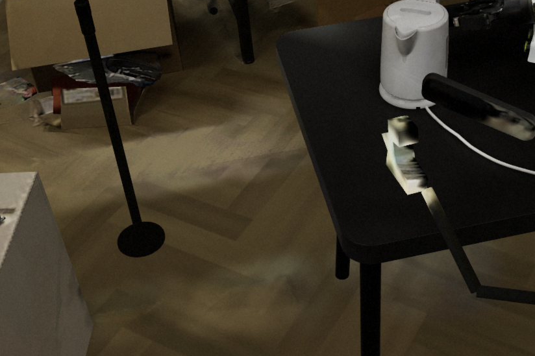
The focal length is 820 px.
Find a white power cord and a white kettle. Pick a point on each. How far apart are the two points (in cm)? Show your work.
White power cord: at (468, 144), depth ~ 151.0 cm
White kettle: at (405, 30), depth ~ 150.3 cm
Gap across the image ~ 24.0 cm
Depth gap = 151.0 - 150.3 = 0.7 cm
Total distance = sqrt(gap across the image**2 + depth gap**2) = sqrt(24.0**2 + 0.7**2) = 24.0 cm
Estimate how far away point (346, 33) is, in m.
1.844
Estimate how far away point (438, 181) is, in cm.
144.8
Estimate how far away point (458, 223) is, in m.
1.366
